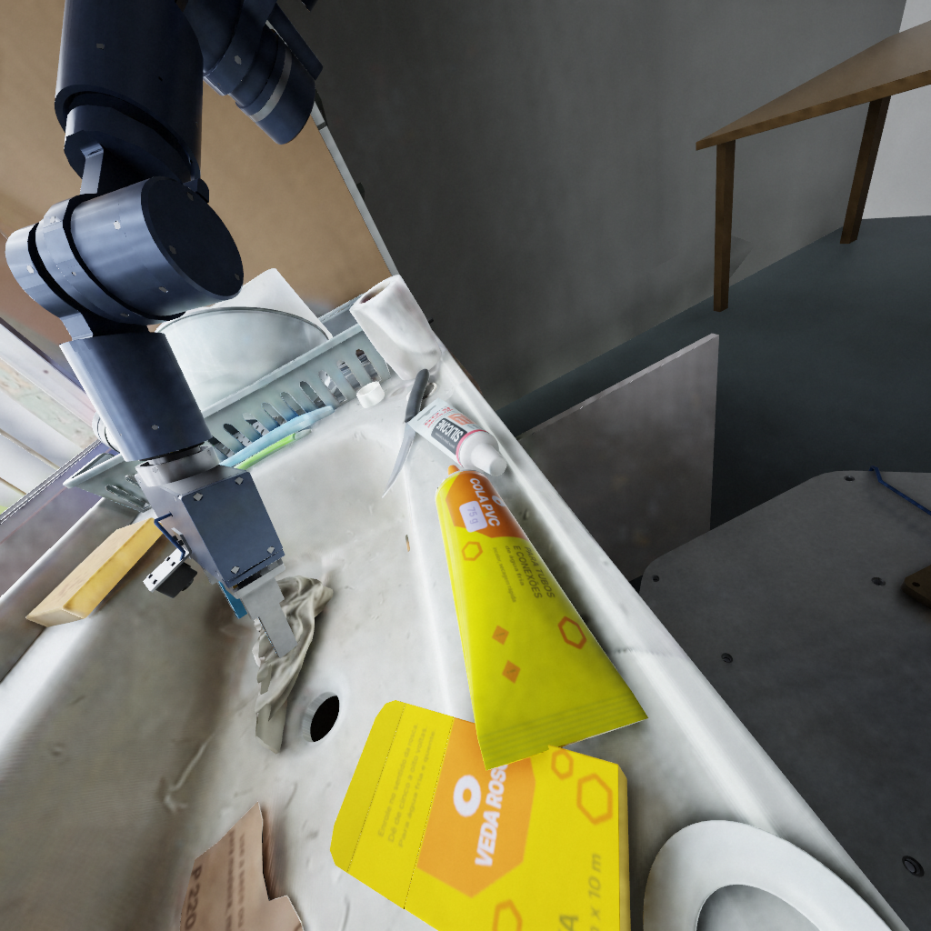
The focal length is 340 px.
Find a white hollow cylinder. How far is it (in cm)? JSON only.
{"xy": [405, 341], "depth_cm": 40.1}
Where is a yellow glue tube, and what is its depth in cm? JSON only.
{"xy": [537, 666], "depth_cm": 12.0}
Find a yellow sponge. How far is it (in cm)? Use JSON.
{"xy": [95, 582], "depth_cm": 34.5}
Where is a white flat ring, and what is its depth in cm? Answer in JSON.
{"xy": [702, 858], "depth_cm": 8.6}
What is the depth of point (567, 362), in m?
1.98
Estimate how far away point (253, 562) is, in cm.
25.5
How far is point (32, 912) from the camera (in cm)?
20.5
